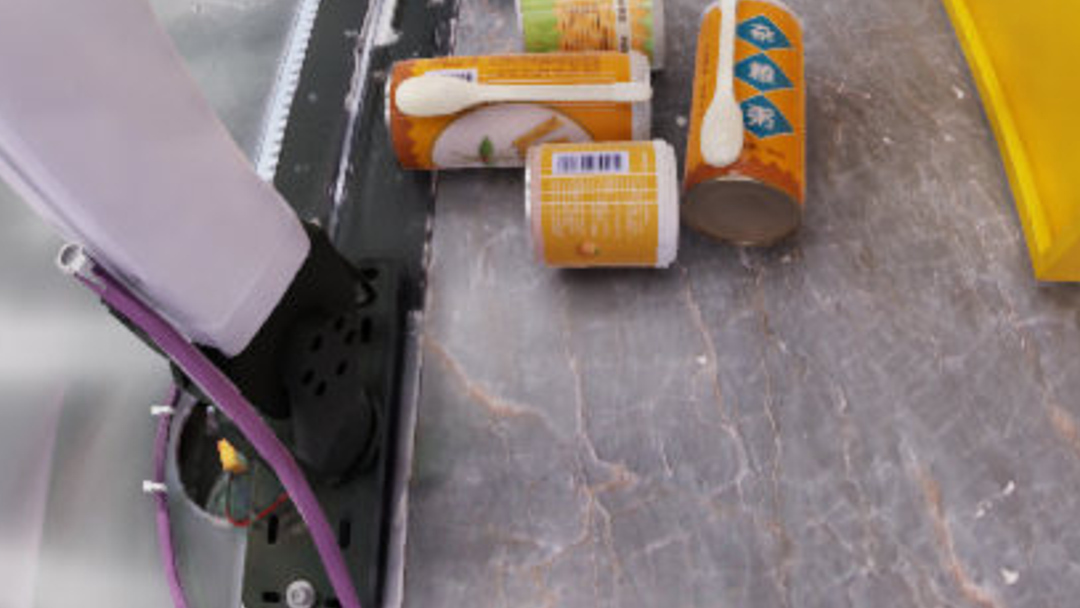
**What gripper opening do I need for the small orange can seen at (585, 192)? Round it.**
roughly 7 centimetres

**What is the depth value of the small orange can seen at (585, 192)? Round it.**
roughly 35 centimetres

